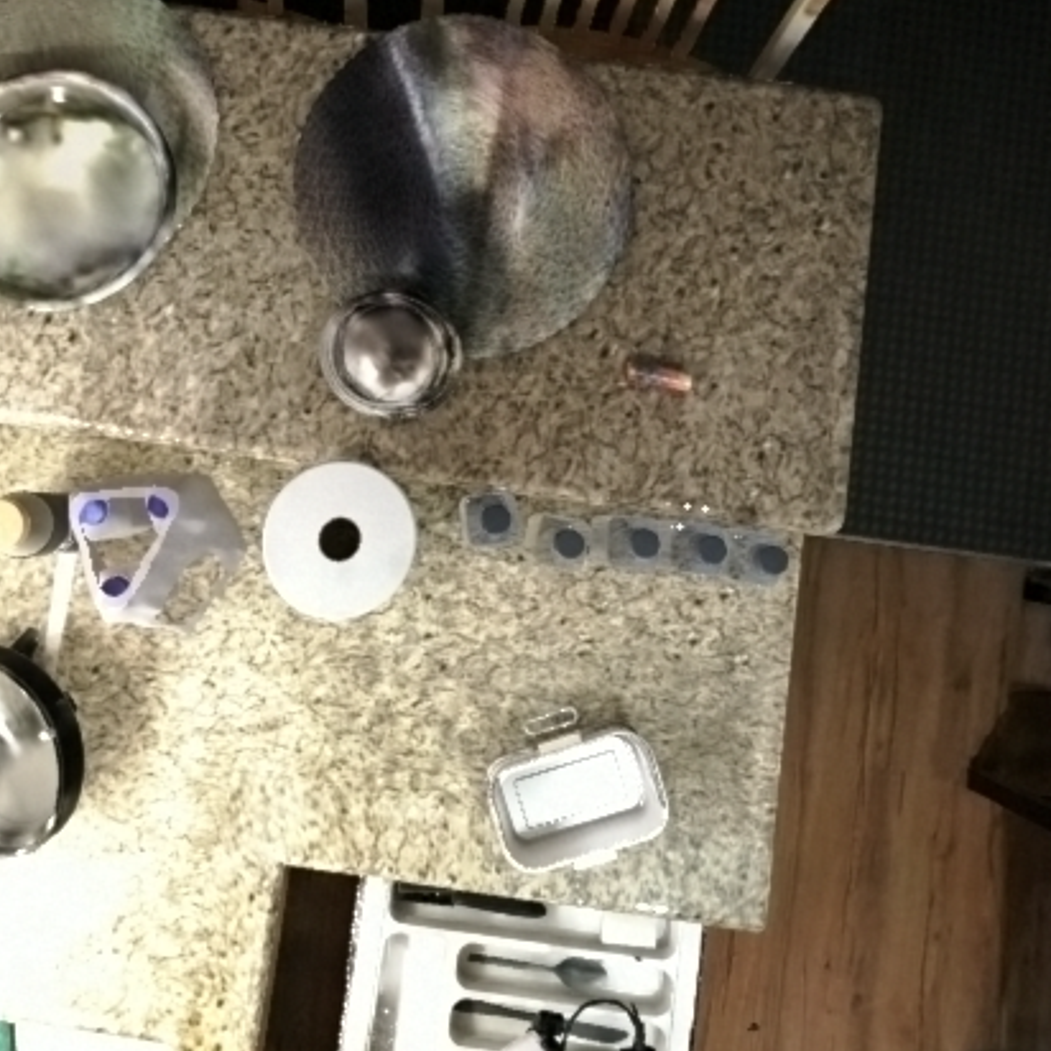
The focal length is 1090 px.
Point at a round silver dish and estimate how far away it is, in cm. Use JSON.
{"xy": [42, 146], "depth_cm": 122.0}
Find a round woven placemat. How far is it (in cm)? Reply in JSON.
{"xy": [465, 169], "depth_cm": 122.3}
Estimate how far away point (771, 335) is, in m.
1.209
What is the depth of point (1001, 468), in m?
2.166
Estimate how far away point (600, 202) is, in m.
1.219
